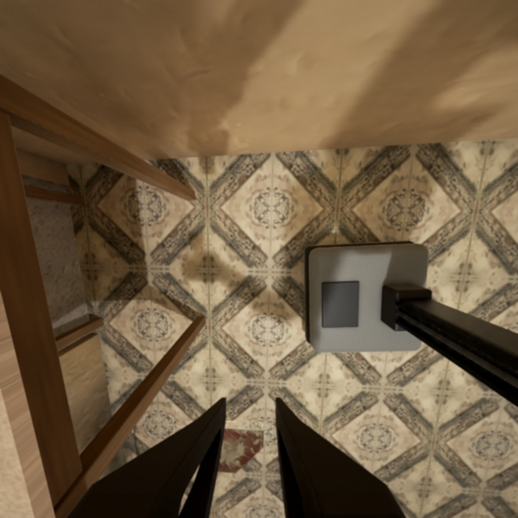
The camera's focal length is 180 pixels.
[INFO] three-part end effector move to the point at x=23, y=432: Left by 301 millimetres / down by 127 millimetres / forward by 127 millimetres
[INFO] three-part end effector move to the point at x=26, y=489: Left by 299 millimetres / down by 203 millimetres / forward by 131 millimetres
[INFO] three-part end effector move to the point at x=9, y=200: Left by 349 millimetres / up by 181 millimetres / forward by 134 millimetres
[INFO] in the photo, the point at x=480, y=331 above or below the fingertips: Above
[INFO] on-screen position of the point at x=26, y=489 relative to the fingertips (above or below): Below
